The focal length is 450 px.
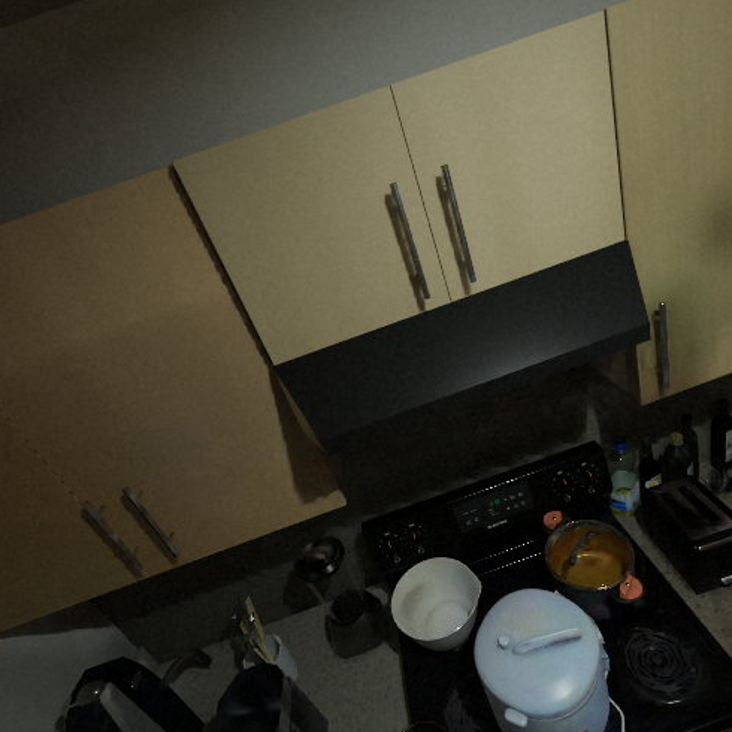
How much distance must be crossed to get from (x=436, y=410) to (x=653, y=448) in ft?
3.52

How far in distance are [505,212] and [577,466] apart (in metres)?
0.84

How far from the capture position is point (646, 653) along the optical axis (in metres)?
1.04

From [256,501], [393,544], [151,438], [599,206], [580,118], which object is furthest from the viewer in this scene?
[393,544]

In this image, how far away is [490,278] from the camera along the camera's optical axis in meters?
0.85

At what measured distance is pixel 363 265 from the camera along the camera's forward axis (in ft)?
2.71

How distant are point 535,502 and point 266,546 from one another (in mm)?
854

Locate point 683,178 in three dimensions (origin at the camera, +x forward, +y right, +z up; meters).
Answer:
(0.798, 0.599, 0.353)

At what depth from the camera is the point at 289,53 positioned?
977 millimetres

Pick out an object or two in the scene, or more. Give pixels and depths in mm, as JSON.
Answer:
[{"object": "cabinet door", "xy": [693, 242], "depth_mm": 846}, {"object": "toaster", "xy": [719, 544], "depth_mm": 1043}, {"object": "white mixing bowl", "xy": [445, 595], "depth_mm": 1326}, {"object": "rice cooker", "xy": [554, 725], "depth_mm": 805}]

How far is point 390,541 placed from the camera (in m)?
1.31

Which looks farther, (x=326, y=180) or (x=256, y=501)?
(x=256, y=501)

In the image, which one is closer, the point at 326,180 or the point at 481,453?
the point at 326,180

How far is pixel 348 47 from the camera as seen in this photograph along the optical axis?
977 millimetres

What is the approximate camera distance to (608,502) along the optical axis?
1365 mm

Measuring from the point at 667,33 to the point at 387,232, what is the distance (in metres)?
0.56

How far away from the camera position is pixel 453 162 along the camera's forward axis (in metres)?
0.77

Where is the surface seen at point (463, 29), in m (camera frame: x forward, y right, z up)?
(0.973, 0.216, 0.726)
